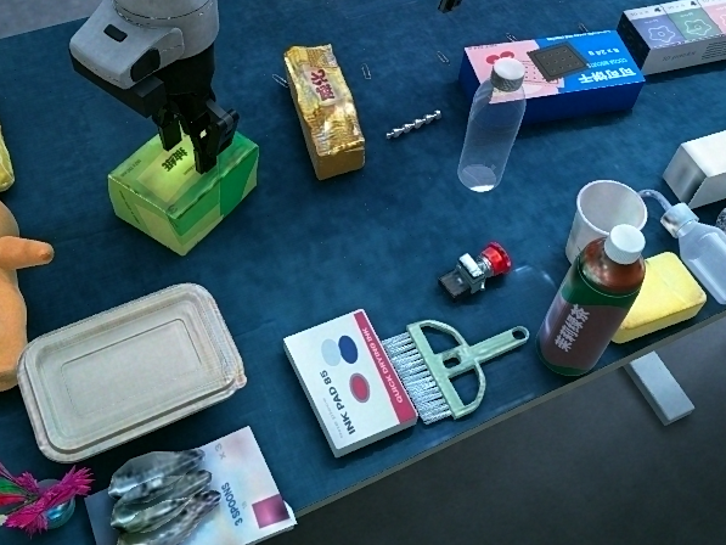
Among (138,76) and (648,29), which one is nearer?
(138,76)

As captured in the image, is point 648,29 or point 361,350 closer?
point 361,350

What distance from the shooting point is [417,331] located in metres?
0.891

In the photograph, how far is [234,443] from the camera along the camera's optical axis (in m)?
0.807

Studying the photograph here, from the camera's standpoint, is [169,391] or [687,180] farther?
[687,180]

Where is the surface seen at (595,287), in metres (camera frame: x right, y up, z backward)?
(0.203, -0.013, -0.753)

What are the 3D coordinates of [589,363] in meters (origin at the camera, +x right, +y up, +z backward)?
(0.224, -0.090, -0.854)

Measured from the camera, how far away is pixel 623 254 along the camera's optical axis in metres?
0.726

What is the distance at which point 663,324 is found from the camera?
0.910m

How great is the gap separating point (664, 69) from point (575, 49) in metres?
0.146

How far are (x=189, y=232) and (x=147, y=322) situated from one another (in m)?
0.126

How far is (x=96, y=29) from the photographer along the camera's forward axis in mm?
731

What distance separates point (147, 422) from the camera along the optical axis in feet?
2.531

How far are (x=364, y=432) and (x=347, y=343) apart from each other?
0.318 feet

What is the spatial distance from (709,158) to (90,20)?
678 mm

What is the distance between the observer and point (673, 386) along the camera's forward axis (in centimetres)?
179.6

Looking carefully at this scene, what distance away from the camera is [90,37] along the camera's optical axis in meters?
0.729
